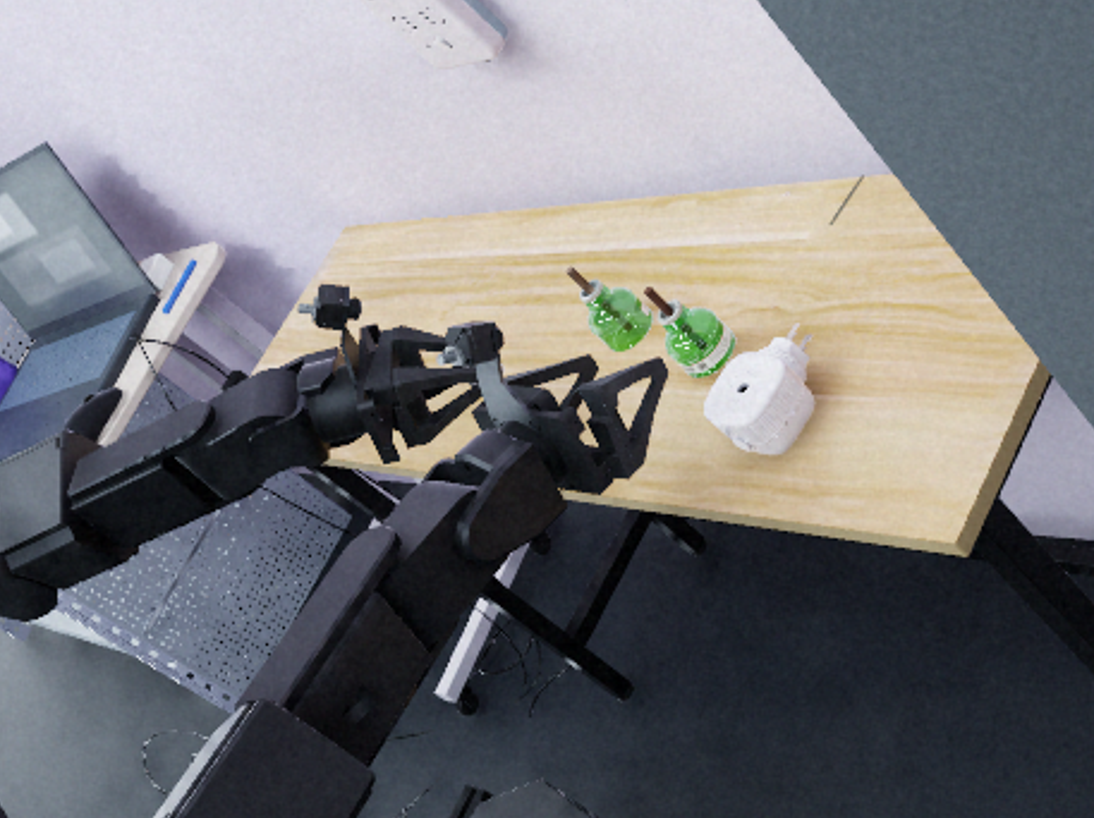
**Question:** More than 0.17 metres wide: is that true of the white mosquito repellent heater @ (769, 376)? Answer yes or no.
**Answer:** No.

